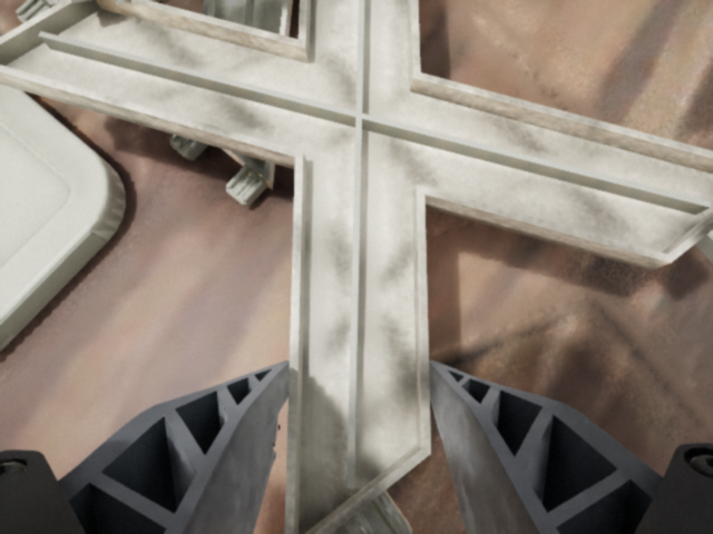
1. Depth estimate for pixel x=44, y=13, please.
Approx. 13.4 cm.
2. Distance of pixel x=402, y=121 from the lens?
Approx. 13.3 cm.
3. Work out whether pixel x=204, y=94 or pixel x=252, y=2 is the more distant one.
Pixel x=252, y=2.
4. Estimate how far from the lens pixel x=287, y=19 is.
Approx. 19.0 cm.
